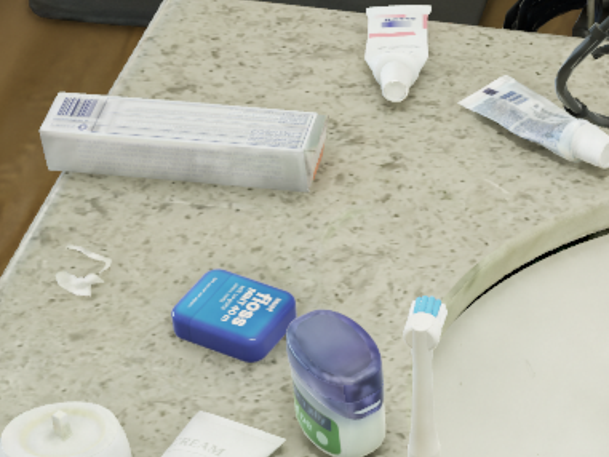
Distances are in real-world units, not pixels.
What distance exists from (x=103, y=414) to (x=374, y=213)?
20.7cm

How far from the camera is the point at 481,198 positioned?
119.7 centimetres

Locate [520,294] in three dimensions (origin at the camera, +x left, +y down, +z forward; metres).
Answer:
(-0.112, 0.035, 1.197)

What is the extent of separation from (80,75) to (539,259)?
1616 millimetres

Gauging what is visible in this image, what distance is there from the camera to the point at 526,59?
1.286 metres

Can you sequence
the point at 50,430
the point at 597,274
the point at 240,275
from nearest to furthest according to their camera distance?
the point at 50,430, the point at 240,275, the point at 597,274

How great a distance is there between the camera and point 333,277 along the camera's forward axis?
1.160m

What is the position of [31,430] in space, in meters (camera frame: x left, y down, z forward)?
(0.125, 0.092, 1.061)

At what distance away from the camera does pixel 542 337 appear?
47.47 inches

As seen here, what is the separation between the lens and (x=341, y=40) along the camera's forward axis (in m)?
1.313

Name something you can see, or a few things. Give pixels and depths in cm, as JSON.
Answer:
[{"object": "toiletry bottle", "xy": [333, 384], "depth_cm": 102.3}, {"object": "long white box", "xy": [171, 146], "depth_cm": 120.9}, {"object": "small blue floss case", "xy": [253, 318], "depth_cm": 111.6}]

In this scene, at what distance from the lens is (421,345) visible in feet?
2.617

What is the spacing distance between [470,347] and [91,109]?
24.0cm

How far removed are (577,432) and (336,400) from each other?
21.9 cm

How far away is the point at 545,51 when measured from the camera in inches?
50.79

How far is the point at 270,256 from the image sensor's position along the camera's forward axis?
3.856 ft

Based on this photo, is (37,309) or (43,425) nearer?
(43,425)

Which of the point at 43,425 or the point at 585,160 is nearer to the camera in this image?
the point at 43,425
